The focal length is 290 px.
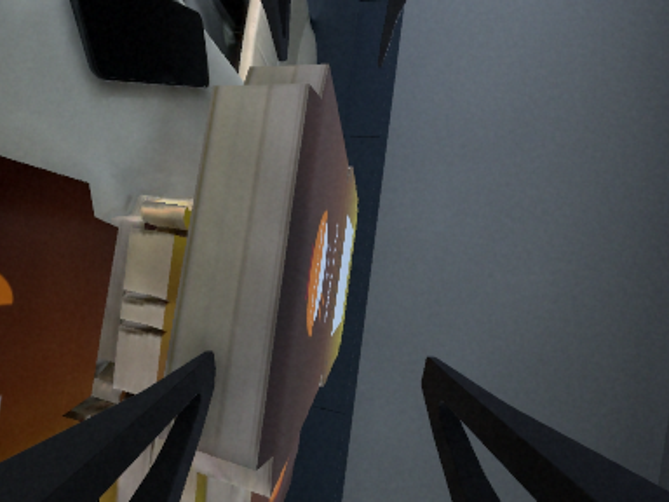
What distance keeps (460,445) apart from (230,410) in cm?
7.9

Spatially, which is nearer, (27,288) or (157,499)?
(157,499)

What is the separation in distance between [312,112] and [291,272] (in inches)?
2.74

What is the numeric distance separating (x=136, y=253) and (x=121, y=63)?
166 mm

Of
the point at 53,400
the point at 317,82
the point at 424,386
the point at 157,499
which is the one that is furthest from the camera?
the point at 53,400

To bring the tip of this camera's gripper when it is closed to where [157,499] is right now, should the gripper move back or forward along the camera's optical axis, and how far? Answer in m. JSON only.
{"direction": "back", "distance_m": 0.035}

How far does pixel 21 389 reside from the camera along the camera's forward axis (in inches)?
6.20

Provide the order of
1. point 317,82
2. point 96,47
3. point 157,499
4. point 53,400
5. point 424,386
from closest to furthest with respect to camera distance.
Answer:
point 157,499, point 424,386, point 317,82, point 53,400, point 96,47

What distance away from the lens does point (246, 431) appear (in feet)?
0.342

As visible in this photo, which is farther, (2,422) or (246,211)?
(2,422)

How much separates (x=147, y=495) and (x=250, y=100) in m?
0.139

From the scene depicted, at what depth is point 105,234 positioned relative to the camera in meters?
0.202

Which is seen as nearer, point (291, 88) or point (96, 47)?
point (291, 88)

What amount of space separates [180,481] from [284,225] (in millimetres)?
88

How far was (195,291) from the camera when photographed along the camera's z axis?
0.112m

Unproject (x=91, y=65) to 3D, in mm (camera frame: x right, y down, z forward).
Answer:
(-198, -148, 209)

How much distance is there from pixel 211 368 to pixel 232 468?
62mm

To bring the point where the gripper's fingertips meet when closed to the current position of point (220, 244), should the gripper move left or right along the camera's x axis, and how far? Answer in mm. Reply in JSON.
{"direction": "left", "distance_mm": 40}

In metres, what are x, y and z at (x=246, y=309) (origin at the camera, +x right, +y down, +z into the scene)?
(-0.036, 0.023, 0.109)

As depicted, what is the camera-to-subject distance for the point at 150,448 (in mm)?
245

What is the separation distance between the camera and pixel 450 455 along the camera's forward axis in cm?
9.1

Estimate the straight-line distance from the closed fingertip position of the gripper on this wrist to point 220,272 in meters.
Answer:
0.053

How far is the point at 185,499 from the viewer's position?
231 millimetres

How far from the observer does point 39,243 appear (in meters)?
0.158

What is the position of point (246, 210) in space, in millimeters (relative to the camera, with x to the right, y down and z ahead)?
(-38, -17, 112)

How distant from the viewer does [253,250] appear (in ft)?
0.363

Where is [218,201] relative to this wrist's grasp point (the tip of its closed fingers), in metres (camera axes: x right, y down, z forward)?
(-0.041, -0.065, 0.004)
